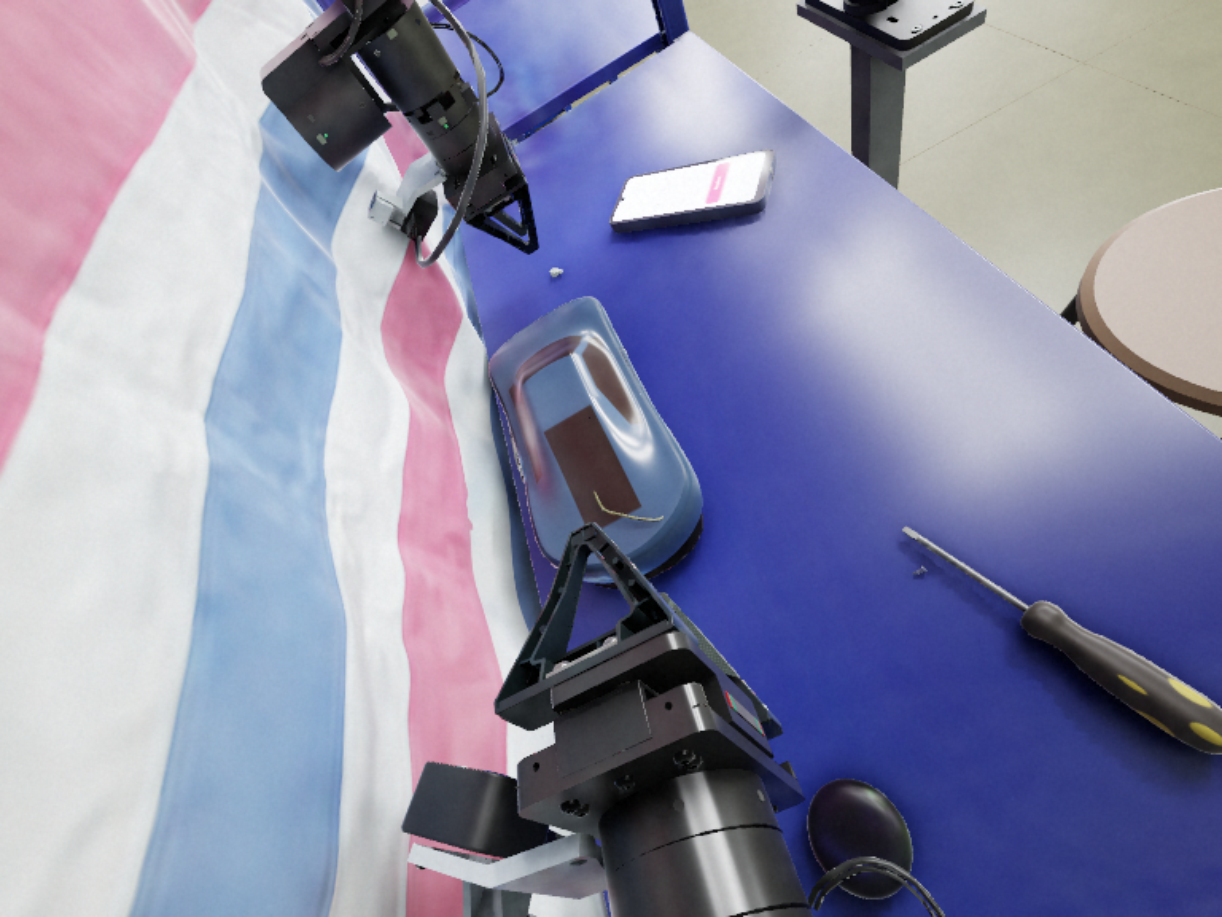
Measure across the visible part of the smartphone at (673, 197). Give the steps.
True span: about 17.0 cm
Edges: (612, 209), (773, 179)
Span in the image = sqrt((773 - 612)^2 + (209 - 179)^2) = 164 px
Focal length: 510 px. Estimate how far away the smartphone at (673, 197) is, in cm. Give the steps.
Depth = focal length * true span / span in the image = 510 * 17.0 / 164 = 52.9 cm
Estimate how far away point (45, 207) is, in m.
0.185
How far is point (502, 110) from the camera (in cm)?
83.7
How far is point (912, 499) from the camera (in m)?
0.315
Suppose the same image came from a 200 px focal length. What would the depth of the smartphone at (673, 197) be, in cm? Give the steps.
Depth = focal length * true span / span in the image = 200 * 17.0 / 164 = 20.7 cm
